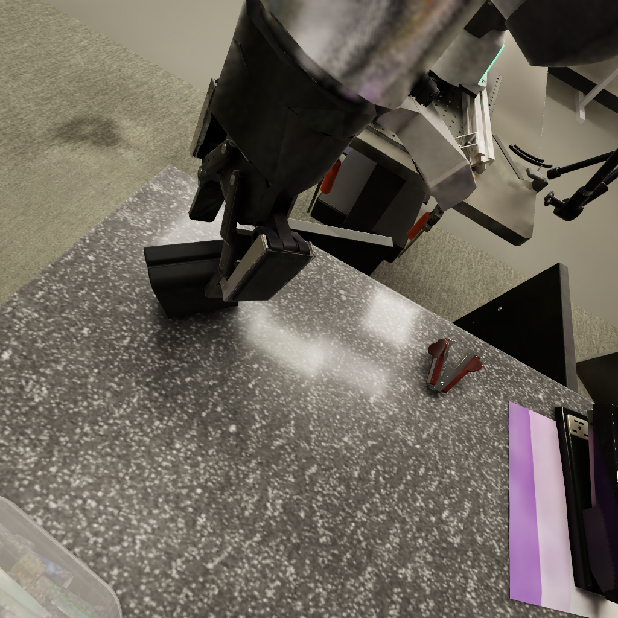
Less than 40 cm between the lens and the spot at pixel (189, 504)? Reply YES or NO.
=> YES
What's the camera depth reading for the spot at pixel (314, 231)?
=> 42.6 cm or so.
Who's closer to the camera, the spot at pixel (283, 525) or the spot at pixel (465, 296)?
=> The spot at pixel (283, 525) is closer to the camera.
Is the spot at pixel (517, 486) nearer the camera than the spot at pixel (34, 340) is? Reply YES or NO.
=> NO
